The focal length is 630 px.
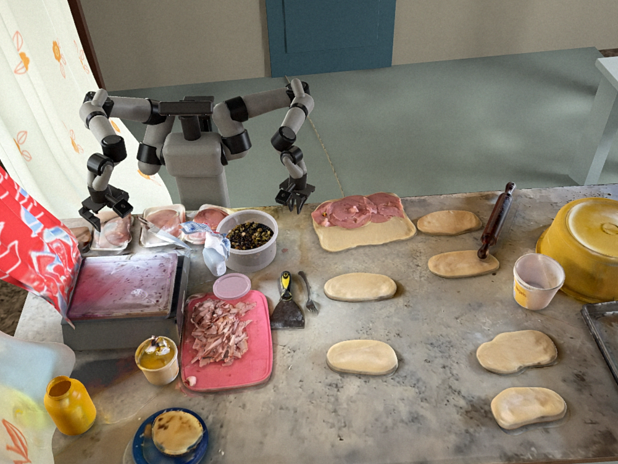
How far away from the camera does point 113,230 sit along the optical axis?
6.974 ft

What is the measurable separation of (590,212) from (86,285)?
5.091ft

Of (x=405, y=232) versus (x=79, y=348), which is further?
(x=405, y=232)

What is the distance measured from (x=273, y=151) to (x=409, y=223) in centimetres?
200.8

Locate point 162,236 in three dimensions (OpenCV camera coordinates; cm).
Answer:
(-48.9, 1.4, 210.4)

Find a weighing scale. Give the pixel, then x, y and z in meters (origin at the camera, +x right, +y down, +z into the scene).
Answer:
(124, 294), at (-0.534, 0.180, 1.824)

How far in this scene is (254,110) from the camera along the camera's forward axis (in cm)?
213.7

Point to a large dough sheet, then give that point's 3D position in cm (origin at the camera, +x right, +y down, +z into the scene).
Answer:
(346, 238), at (12.4, 2.1, 211.5)

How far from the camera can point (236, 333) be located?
1824 mm

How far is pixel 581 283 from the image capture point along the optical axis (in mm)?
1890

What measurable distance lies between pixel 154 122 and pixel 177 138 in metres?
0.093

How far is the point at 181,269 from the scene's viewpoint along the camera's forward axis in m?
1.914

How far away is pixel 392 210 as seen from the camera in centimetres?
220.0

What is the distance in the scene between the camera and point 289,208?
81.54 inches

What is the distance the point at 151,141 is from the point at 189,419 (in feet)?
3.240

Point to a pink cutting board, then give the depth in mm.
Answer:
(238, 377), 1735 mm

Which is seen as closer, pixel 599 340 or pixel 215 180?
pixel 599 340

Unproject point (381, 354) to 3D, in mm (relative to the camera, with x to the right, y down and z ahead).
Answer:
(204, 345, 1777)

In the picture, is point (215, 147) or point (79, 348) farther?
point (215, 147)

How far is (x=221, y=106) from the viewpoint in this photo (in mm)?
2109
